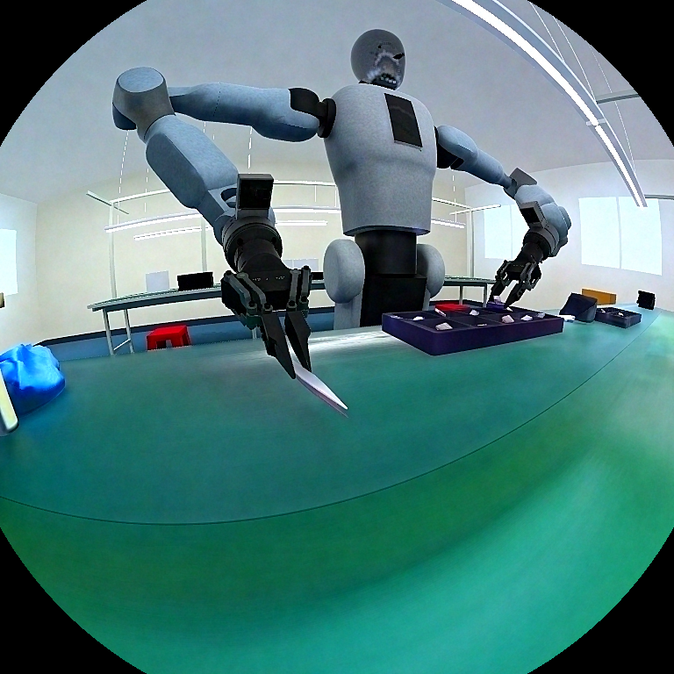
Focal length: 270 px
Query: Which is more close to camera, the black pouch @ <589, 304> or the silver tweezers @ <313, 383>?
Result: silver tweezers
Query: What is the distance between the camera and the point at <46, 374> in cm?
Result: 16.0
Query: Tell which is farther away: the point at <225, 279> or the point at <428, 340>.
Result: point at <428, 340>
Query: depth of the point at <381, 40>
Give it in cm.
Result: 35.1
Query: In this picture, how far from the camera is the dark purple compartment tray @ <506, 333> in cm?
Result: 33.2
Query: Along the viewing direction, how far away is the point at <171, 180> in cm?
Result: 29.7
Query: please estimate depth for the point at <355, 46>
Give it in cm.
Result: 39.6
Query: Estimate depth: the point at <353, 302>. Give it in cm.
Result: 55.3
